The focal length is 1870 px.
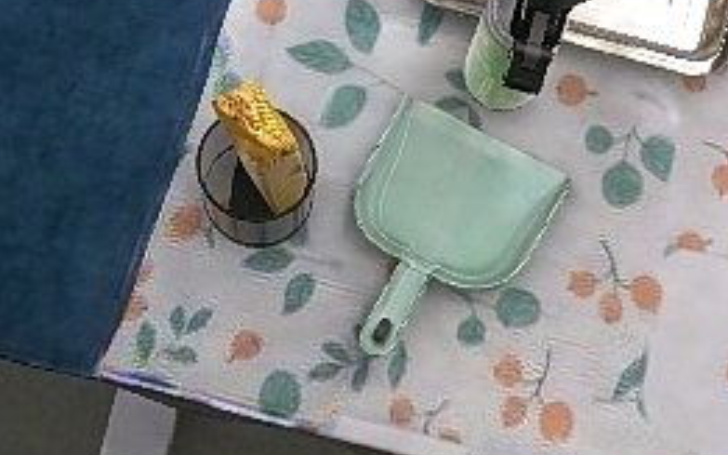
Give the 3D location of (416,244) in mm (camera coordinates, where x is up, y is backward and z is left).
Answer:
(-12, -1383, -39)

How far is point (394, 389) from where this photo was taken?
4.463ft

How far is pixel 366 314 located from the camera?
1373mm

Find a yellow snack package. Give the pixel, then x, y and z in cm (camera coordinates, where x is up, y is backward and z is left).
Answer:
[238,107], at (7.8, -123.1, 8.2)

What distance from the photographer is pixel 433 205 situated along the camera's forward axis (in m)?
1.390

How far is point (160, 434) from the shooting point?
2032mm

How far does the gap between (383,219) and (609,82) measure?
0.204 metres

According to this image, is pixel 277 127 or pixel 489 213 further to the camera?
pixel 489 213

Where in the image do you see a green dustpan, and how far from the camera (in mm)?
(478, 194), 1392 mm

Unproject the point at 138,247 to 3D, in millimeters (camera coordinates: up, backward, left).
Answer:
(-14, -1377, 165)

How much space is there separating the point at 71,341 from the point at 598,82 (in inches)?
17.30

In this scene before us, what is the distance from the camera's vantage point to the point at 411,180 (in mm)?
1393

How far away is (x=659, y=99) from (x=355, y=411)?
0.334 metres

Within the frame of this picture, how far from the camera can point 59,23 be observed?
55.62 inches

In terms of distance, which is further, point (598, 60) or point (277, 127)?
point (598, 60)

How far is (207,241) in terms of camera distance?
137.4 cm

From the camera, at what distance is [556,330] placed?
137.5 cm

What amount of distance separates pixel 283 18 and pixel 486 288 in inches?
10.09
